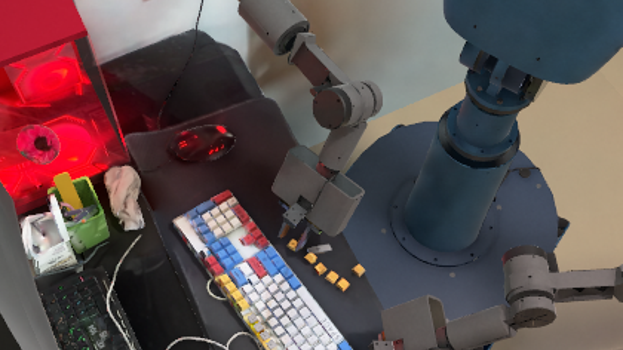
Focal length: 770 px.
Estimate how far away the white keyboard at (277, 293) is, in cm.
129.1
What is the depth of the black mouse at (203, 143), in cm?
145.6
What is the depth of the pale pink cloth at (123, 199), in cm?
145.3
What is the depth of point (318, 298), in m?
1.32
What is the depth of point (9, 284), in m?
0.90
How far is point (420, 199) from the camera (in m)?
1.71
